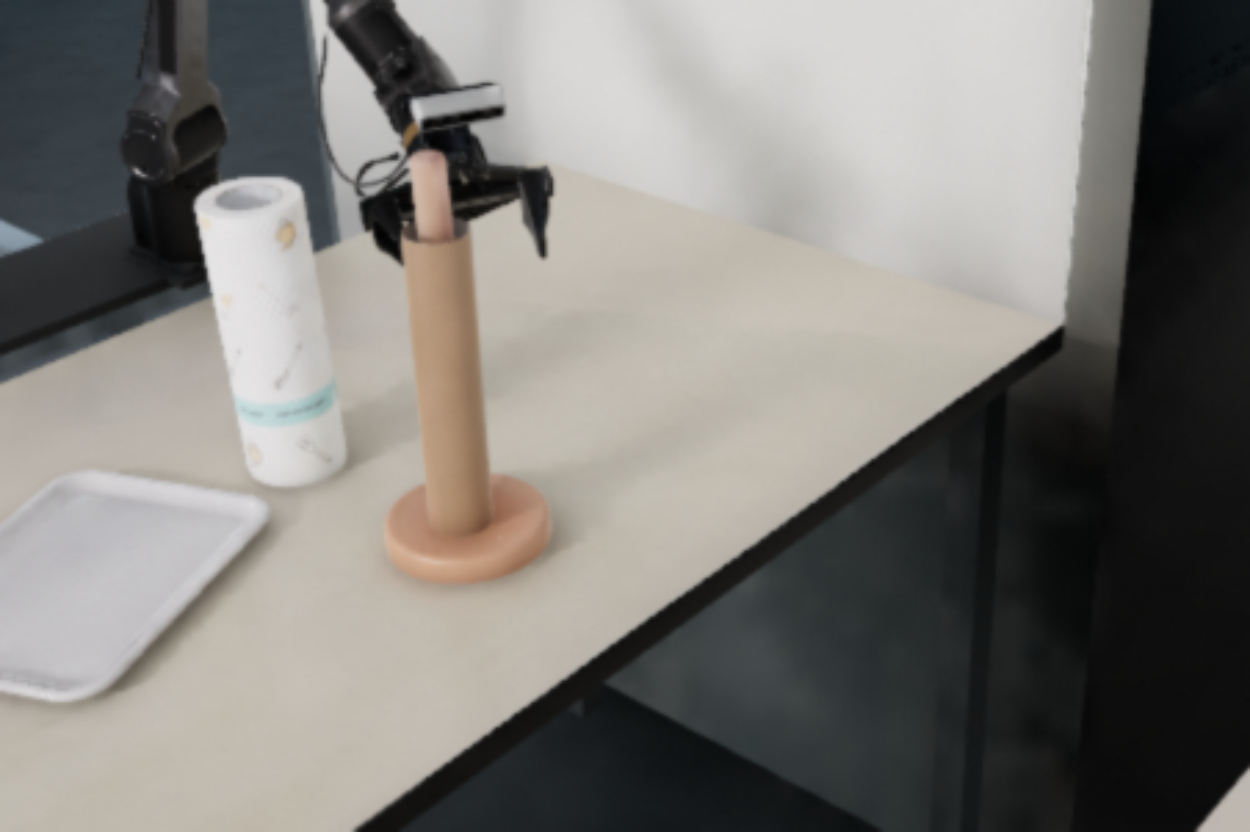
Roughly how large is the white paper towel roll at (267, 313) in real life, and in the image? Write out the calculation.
Physical size ≈ 25.6 cm
Edge pixels: (244, 177), (297, 486)
Size in pixels = √((297 - 244)² + (486 - 177)²) = 314 px
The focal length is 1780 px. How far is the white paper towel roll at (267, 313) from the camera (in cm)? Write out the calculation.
Distance from the camera = focal length × physical size / size in pixels = 1780 × 25.6 / 314 = 145.1 cm
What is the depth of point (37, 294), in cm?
171.9
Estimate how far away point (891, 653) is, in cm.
203.8
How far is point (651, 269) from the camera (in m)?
1.83
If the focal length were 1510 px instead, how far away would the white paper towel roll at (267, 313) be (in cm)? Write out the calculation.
Distance from the camera = focal length × physical size / size in pixels = 1510 × 25.6 / 314 = 123.1 cm
